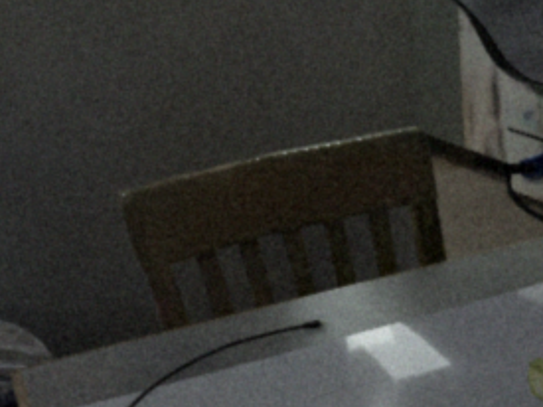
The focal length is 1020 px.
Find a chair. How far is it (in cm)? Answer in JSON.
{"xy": [340, 166], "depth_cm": 136.8}
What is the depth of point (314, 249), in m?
2.19
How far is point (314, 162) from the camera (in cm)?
135.7
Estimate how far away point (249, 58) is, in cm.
199.8
